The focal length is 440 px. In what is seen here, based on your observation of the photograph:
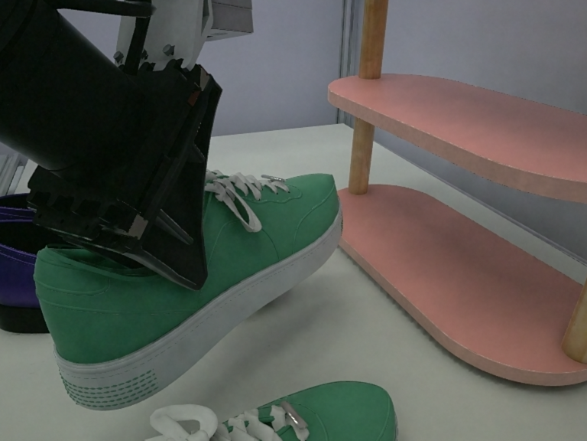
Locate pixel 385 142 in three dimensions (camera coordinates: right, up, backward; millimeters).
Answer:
(206, 175, -979)

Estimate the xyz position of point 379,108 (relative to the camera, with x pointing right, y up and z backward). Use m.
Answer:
(0.088, 0.115, -0.451)

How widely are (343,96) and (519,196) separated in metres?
0.347

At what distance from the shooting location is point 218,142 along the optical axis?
0.950 meters

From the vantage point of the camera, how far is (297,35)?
0.984 meters

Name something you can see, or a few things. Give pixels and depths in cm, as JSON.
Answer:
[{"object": "green shoe", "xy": [209, 418], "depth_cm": 22.4}, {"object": "pink shoe shelf", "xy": [399, 227], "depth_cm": 57.3}]

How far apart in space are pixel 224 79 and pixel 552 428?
86.1 centimetres

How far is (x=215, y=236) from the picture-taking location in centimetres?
28.2

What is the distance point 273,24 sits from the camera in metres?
0.954

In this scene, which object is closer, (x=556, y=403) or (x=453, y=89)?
(x=556, y=403)

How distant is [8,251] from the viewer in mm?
391

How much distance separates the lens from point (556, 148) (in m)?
0.343

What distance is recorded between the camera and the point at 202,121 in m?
0.233

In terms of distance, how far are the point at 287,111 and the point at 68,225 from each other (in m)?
0.906

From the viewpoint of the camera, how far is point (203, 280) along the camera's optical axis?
26.7 centimetres

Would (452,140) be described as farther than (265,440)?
Yes

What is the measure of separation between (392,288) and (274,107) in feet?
2.245

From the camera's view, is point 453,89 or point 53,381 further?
point 453,89
